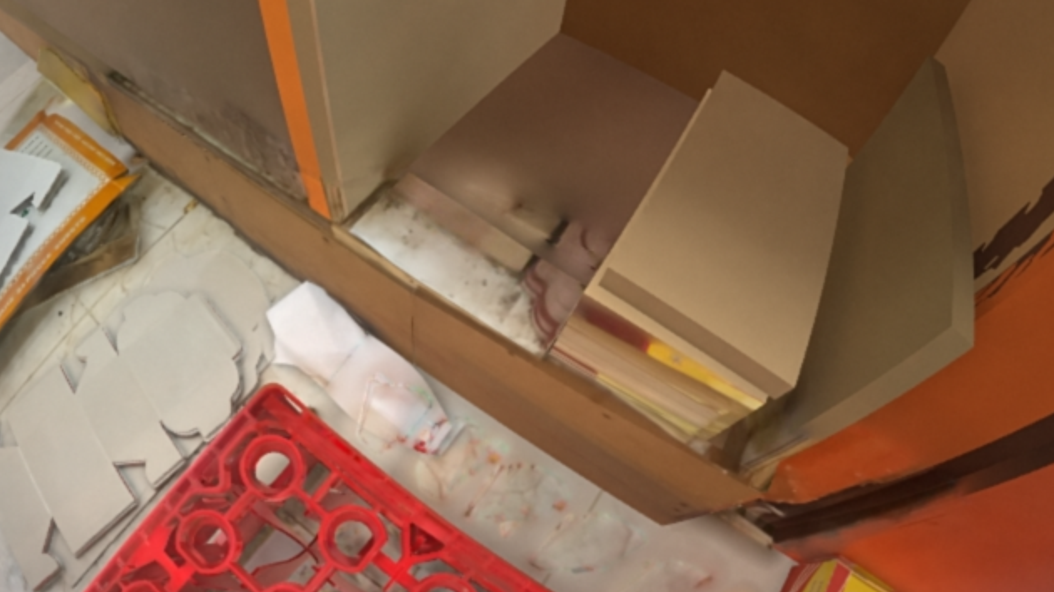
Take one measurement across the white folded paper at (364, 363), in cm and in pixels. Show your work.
Actual span ≈ 8.0 cm
Edges: (334, 400), (382, 343)
Span in the image = √((382 − 334)² + (400 − 343)²) = 75 px
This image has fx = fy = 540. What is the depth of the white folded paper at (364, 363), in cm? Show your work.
Depth = focal length × actual span ÷ span in the image = 540 × 8.0 ÷ 75 = 57.6 cm
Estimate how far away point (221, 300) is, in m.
0.599
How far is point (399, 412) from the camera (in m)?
0.542
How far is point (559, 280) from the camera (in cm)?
42.5
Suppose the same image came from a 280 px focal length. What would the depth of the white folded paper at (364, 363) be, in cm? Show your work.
Depth = focal length × actual span ÷ span in the image = 280 × 8.0 ÷ 75 = 29.9 cm
